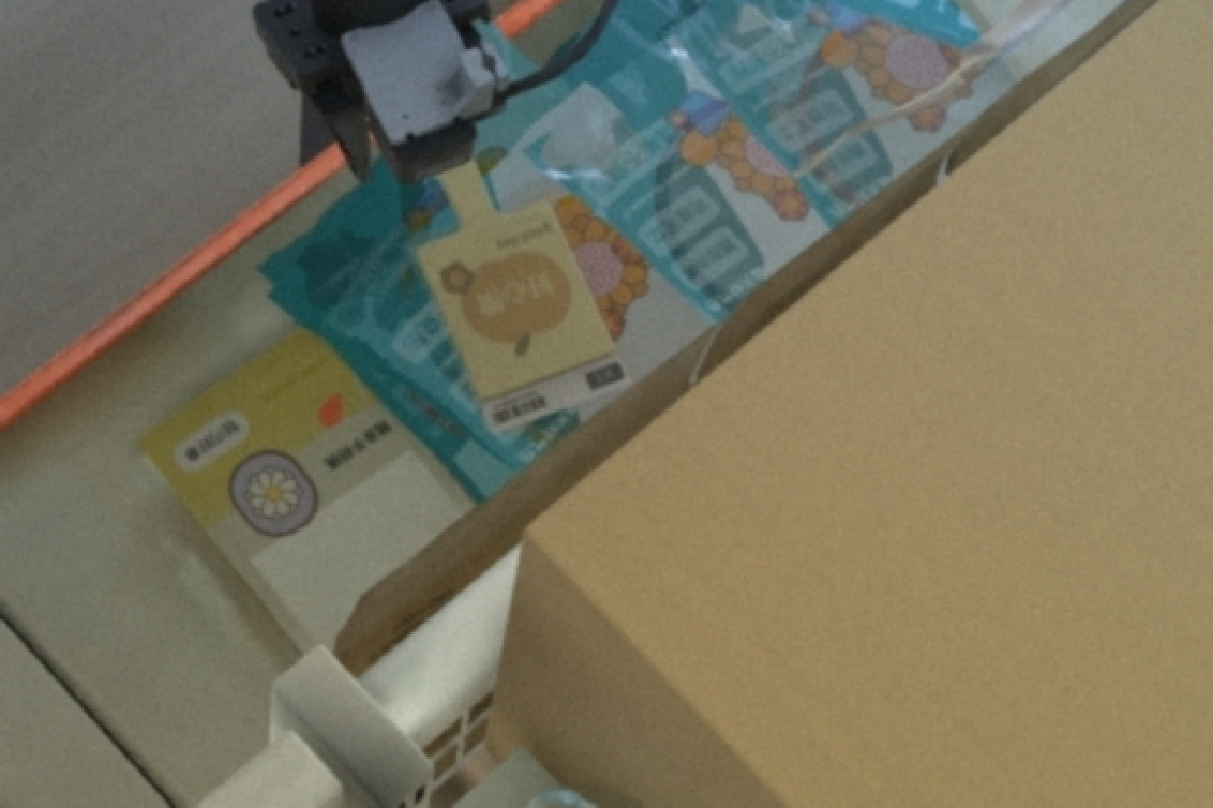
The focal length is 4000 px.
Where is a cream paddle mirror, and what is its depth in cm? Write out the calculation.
Pixel: (508, 286)
Edges: (439, 321), (582, 258)
Apparent span = √((582 - 439)² + (321 - 258)²) = 156 px
Physical span ≈ 8.2 cm
Distance = focal length × physical span / apparent span = 4000 × 8.2 / 156 = 210.3 cm
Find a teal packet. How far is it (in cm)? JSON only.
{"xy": [391, 223], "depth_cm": 207.5}
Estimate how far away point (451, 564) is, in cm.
175.8
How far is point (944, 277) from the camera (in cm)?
151.5
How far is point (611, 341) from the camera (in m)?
2.048
